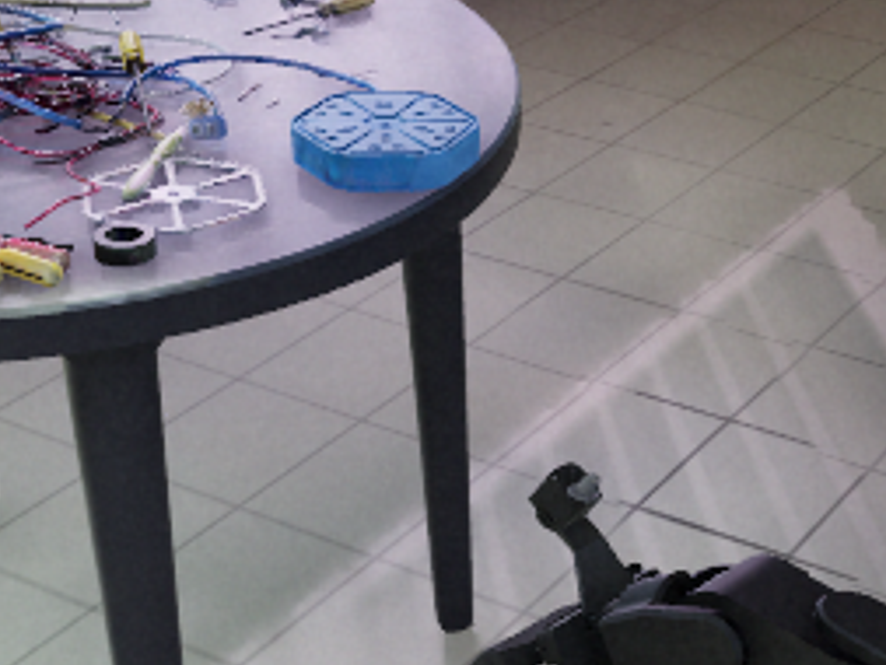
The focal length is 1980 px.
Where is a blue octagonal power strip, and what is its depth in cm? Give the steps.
Pixel: (330, 131)
Endpoints: (291, 141), (479, 141)
Size in pixels = 479 - 291 = 188 px
True size ≈ 14.9 cm
Depth = focal length * true size / size in pixels = 1980 * 14.9 / 188 = 156.9 cm
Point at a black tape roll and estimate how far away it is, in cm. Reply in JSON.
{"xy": [131, 236], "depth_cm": 144.9}
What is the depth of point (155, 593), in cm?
155.3
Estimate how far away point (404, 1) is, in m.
1.949
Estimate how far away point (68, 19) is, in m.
1.870
